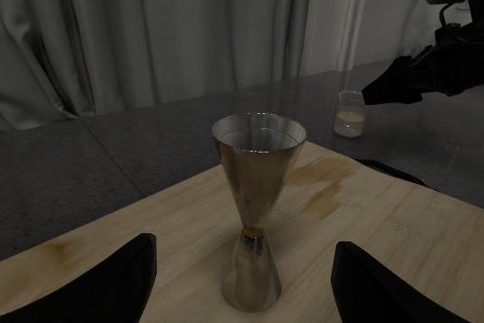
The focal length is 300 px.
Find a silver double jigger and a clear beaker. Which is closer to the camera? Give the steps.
Silver double jigger: pixel (251, 161), depth ≈ 13.1 cm
Clear beaker: pixel (347, 117), depth ≈ 44.6 cm
Depths: 13.1 < 44.6
Closer to the camera: silver double jigger
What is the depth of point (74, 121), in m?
0.48
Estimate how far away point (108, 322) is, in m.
0.08
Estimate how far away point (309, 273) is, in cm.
21.3
